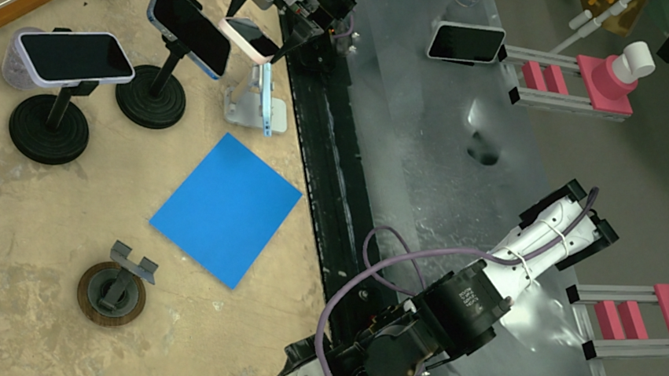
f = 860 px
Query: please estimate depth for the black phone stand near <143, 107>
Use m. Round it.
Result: 1.3
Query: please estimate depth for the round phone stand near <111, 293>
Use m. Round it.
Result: 1.1
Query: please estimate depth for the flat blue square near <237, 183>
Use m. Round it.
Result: 1.4
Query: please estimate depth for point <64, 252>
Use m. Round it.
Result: 1.2
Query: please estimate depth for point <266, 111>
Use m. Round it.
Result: 1.3
